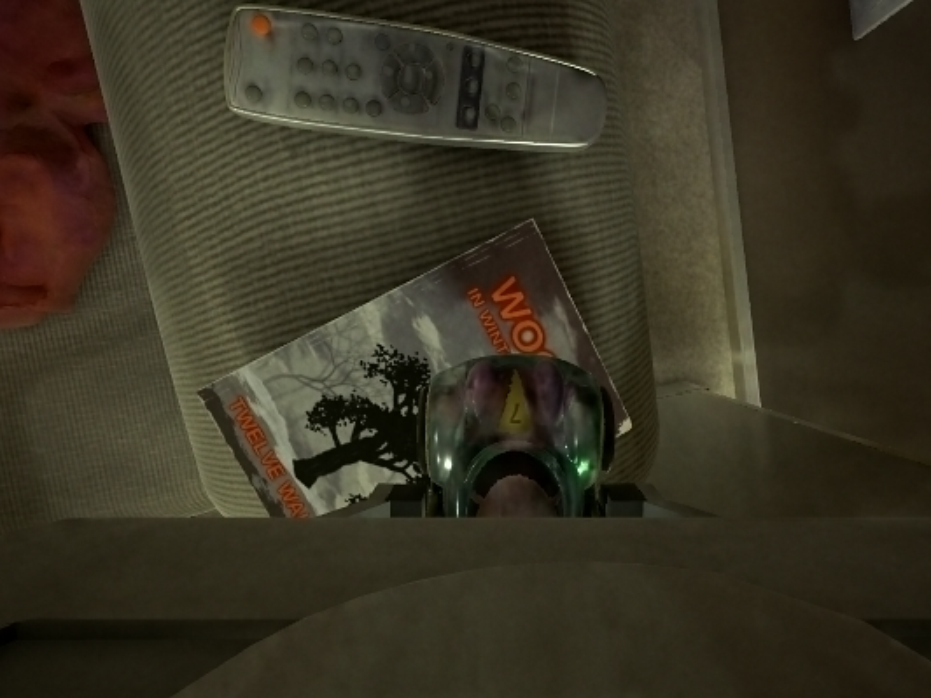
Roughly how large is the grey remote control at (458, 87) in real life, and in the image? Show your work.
Real size ≈ 16.8 cm
Endpoints: (224, 59), (606, 106)
Size in pixels = √((606 − 224)² + (106 − 59)²) = 385 px
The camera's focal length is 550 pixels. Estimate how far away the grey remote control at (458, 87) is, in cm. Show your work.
Depth = focal length × real size ÷ size in pixels = 550 × 16.8 ÷ 385 = 24.0 cm
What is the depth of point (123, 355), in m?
0.528
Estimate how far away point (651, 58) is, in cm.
95.0
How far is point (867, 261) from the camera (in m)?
0.653
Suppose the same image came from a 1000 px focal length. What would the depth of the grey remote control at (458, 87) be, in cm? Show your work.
Depth = focal length × real size ÷ size in pixels = 1000 × 16.8 ÷ 385 = 43.6 cm
